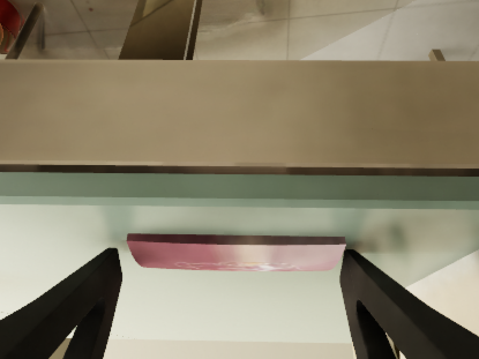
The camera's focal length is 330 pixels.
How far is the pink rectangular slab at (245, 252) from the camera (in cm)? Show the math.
Actual size ≈ 6.4 cm
Endpoints: (130, 251), (342, 254)
Size in the image = √((342 − 130)² + (254 − 251)²) = 212 px
Distance = focal length × actual size / size in the image = 330 × 6.4 / 212 = 10.0 cm
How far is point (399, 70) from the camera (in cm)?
10.5
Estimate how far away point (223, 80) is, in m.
0.104
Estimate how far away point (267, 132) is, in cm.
9.3
